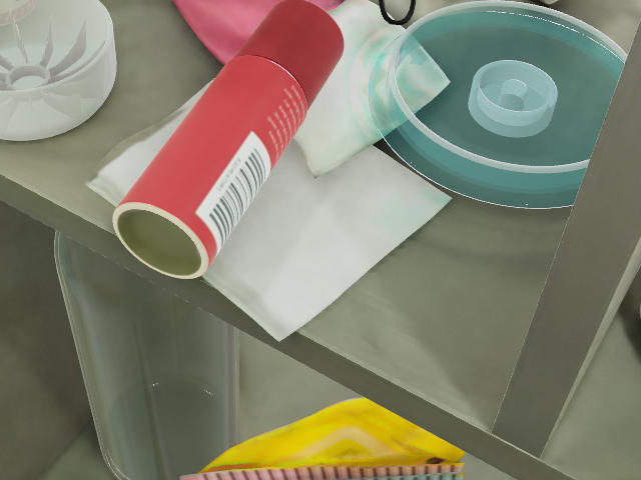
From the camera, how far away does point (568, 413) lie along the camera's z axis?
1.022ft

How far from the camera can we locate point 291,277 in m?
0.339

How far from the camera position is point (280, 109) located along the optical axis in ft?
1.144

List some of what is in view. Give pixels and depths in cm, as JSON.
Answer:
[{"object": "red cylinder", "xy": [180, 231], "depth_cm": 32.1}, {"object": "translucent teal lid", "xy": [512, 116], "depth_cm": 38.2}]

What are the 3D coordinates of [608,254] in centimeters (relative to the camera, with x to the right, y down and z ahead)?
(6.7, 0.3, 23.0)

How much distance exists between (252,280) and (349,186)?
0.056 m

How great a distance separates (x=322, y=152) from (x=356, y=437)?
276 millimetres

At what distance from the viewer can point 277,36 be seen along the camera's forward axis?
1.195 feet

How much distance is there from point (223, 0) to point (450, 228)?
151 millimetres

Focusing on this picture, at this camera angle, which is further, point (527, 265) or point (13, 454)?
point (13, 454)

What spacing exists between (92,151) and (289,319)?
0.354ft

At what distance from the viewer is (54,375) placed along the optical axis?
0.677m

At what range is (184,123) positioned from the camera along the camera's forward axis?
1.114 ft

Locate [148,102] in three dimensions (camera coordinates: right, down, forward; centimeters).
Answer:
(-6.8, -5.5, 39.6)

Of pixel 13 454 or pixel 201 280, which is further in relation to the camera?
pixel 13 454

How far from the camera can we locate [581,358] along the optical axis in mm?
259

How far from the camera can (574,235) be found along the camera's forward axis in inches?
9.13
